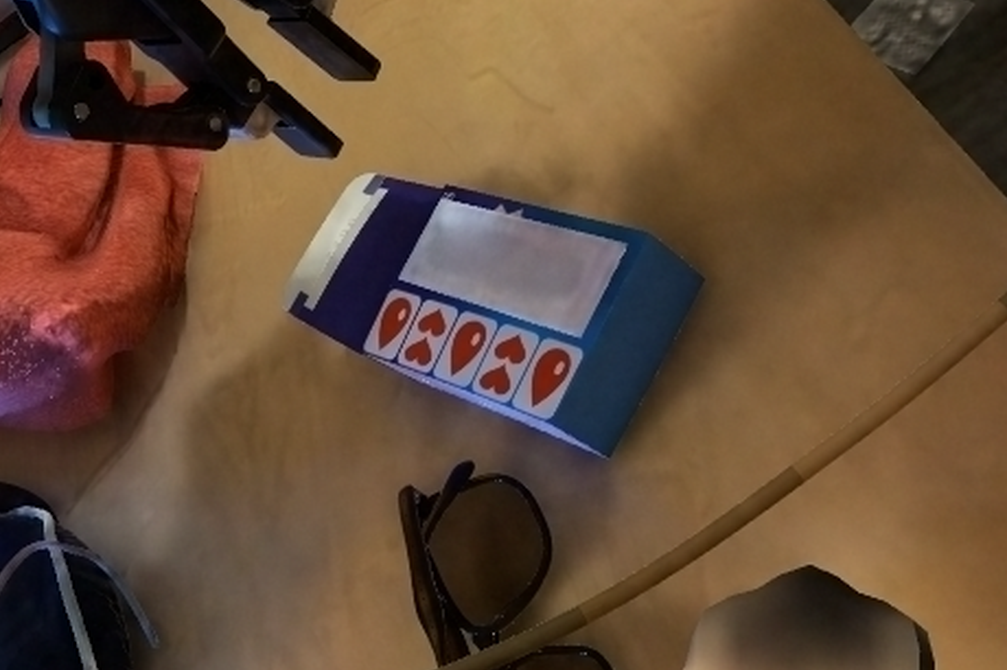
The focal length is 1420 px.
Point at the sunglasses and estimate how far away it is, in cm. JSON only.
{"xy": [484, 585], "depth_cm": 48.7}
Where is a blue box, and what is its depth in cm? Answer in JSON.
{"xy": [563, 287], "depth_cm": 47.5}
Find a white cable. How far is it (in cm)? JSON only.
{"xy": [71, 614], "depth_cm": 56.5}
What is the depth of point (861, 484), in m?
0.418
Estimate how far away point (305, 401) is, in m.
0.597
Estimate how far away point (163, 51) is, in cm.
44.4
